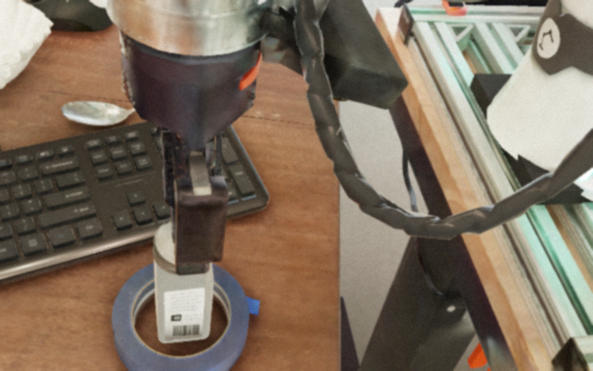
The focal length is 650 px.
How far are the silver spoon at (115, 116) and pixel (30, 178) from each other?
~13.2 cm
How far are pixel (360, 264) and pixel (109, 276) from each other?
~106.3 cm
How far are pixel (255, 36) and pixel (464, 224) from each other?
~13.3 cm
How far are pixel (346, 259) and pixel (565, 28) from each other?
~109.2 cm
